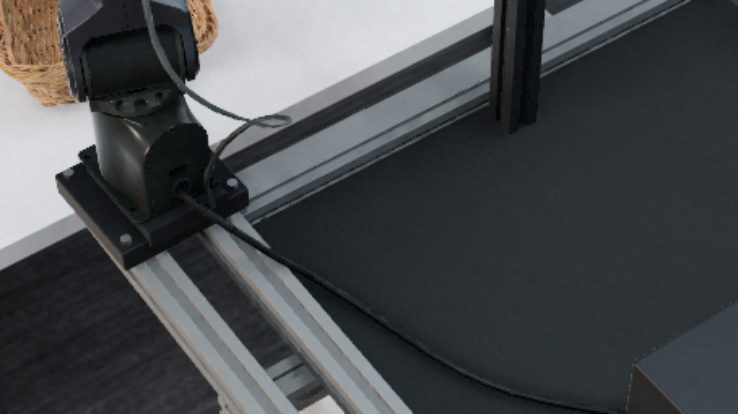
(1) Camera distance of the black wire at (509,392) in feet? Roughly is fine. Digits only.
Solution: 5
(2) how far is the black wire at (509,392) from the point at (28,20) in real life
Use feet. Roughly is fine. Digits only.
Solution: 2
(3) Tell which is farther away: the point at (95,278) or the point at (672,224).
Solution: point at (95,278)
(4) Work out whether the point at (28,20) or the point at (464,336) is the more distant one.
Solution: point at (28,20)
